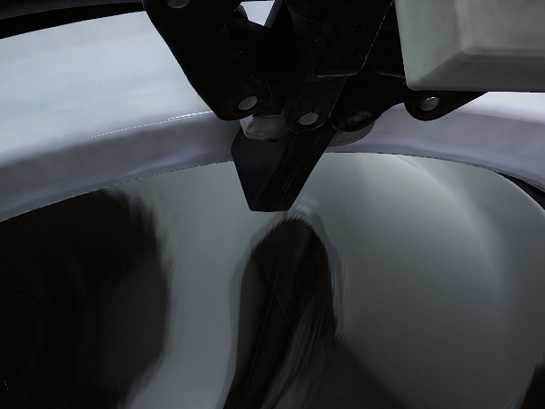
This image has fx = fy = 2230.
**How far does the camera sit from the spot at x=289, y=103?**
The distance between the camera and the spot at x=289, y=103 comes out to 53.6 centimeters.

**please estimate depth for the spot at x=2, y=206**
From the viewpoint of this photo, the spot at x=2, y=206 is 57.0 centimeters away.

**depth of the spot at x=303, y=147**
Relative to the camera, the spot at x=303, y=147 sits at a depth of 55.5 centimeters.

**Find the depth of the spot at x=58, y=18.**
The spot at x=58, y=18 appears at a camera distance of 130.2 centimeters.

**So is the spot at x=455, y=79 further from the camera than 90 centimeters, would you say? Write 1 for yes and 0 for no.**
0

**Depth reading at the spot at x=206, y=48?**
The range from the camera to the spot at x=206, y=48 is 50.5 centimeters.

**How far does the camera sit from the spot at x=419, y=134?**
In camera coordinates, the spot at x=419, y=134 has a depth of 61.3 centimeters.

